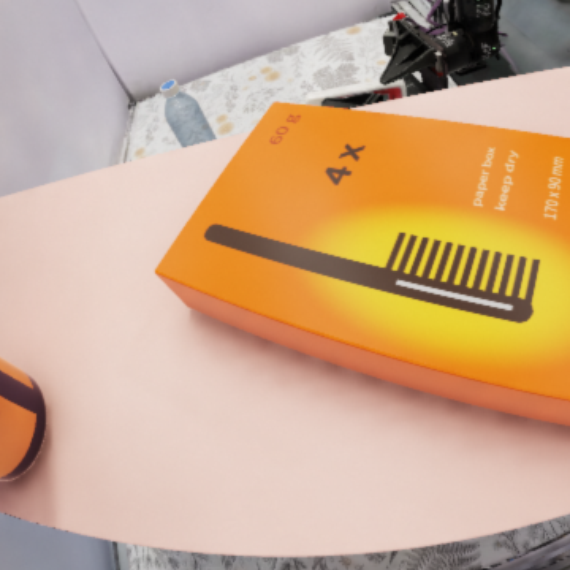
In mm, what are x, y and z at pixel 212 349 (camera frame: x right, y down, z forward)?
(-28, 25, 176)

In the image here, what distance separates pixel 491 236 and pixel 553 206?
0.024 meters

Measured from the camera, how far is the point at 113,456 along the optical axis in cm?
16.4

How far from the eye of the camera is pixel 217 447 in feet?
0.510

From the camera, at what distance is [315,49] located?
3.205 feet

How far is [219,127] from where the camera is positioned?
923 millimetres

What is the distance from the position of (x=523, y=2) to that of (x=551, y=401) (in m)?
1.155

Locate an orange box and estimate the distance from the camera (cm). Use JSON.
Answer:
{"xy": [439, 217], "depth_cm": 14.1}

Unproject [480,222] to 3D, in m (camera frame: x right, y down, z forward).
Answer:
(0.061, -0.018, 0.135)

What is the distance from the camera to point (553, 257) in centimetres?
12.0

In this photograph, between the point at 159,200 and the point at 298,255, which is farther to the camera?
the point at 159,200

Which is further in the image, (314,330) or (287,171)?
(287,171)

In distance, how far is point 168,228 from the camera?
0.217 m

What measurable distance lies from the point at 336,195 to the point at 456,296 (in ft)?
0.188

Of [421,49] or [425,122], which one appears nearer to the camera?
[425,122]

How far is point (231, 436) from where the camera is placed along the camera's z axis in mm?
156

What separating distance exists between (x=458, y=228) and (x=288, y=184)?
0.065 metres

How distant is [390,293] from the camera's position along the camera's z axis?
13.4 cm

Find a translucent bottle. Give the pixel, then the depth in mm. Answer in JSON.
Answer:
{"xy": [192, 114], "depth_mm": 715}
